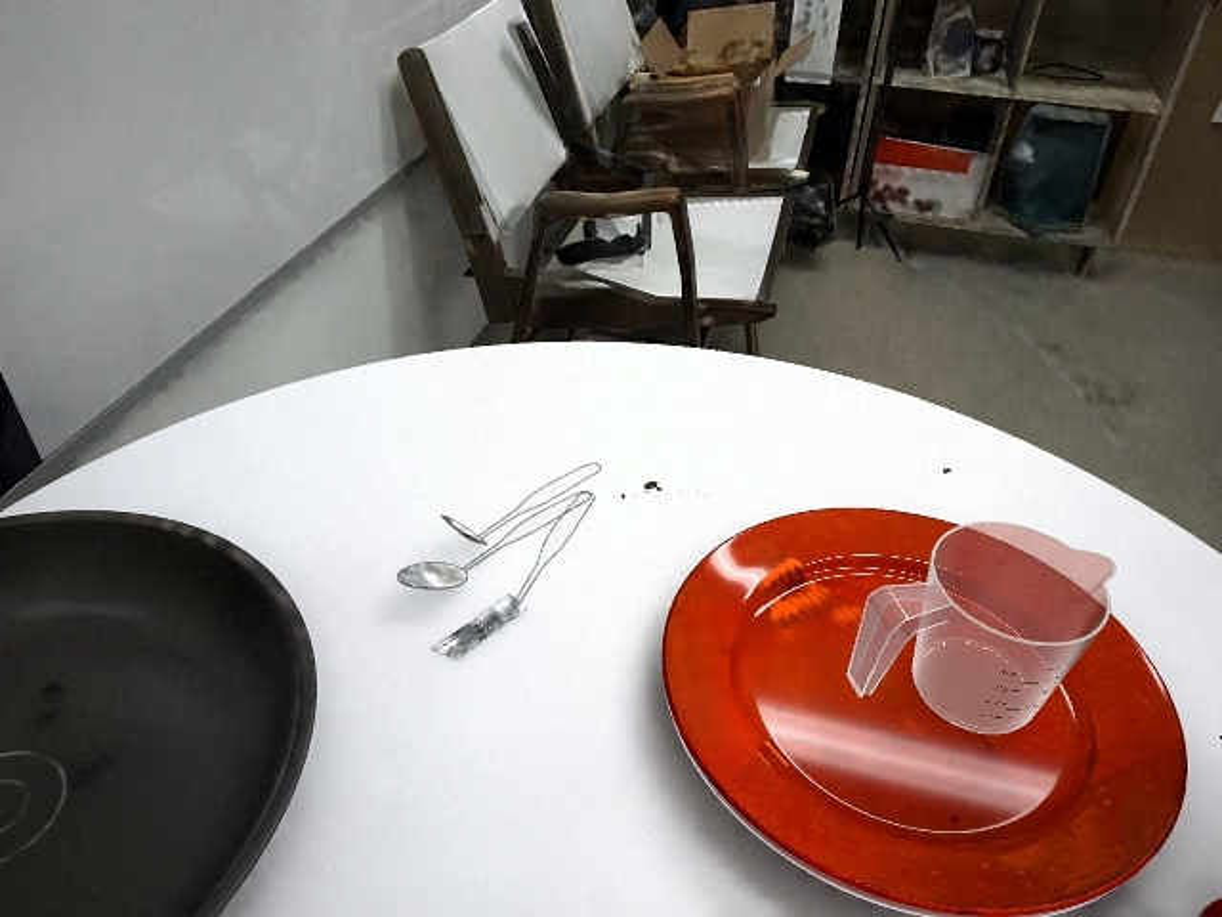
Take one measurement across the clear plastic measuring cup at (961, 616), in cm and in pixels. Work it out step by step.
True size ≈ 9.6 cm
Opposite edges: (874, 590), (1082, 654)
Size in the image = √((1082 − 874)² + (654 − 590)²) = 218 px
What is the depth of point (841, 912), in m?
0.415
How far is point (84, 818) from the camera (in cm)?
43.5
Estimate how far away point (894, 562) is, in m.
0.563
